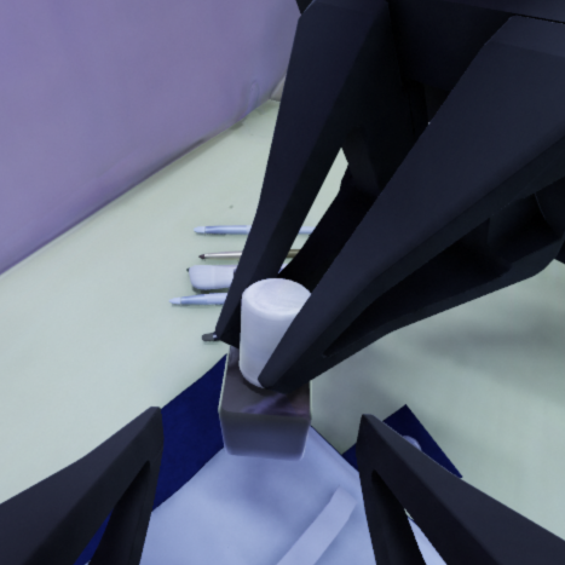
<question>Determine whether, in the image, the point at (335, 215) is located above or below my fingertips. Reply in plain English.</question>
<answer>The point at (335, 215) appears above the fingertips in the image.</answer>
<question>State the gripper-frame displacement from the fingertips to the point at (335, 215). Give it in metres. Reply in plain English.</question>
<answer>In the tool frame, the point at (335, 215) is offset from the fingertips by 0.022 m to the right, 0.053 m up and 0.035 m forward.</answer>
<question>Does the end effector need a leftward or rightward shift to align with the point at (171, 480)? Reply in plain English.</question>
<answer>From the hand's current position, the point at (171, 480) is to the left.</answer>
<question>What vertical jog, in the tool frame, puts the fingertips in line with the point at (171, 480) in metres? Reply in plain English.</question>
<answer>In the gripper frame, the vertical correction needed to align with the point at (171, 480) is 0.084 m down.</answer>
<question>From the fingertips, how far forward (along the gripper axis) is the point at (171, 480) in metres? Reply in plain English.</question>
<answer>The axial distance from the jaws to the point at (171, 480) is 0.051 m.</answer>
